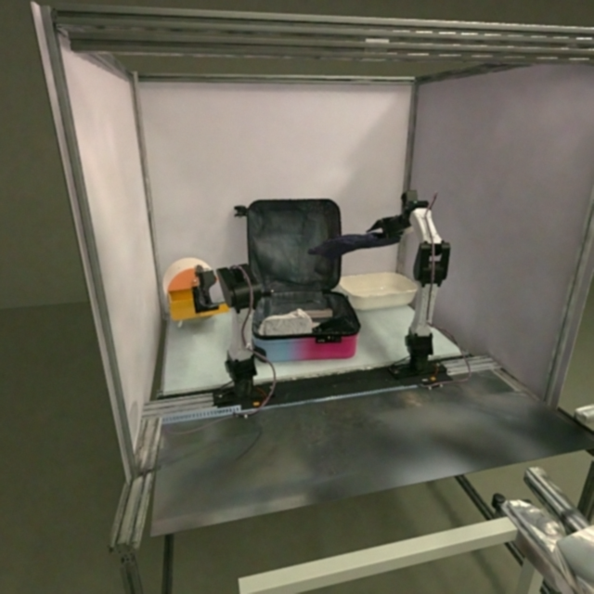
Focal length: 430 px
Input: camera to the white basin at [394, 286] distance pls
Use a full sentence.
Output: The white basin at [394, 286] has a depth from the camera of 2.25 m.
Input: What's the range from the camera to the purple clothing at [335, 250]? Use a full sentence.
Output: The purple clothing at [335, 250] has a depth from the camera of 1.85 m.
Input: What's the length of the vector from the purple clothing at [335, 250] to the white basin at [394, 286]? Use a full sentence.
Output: The straight-line distance between the purple clothing at [335, 250] and the white basin at [394, 286] is 0.55 m.
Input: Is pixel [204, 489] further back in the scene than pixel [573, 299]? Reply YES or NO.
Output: NO
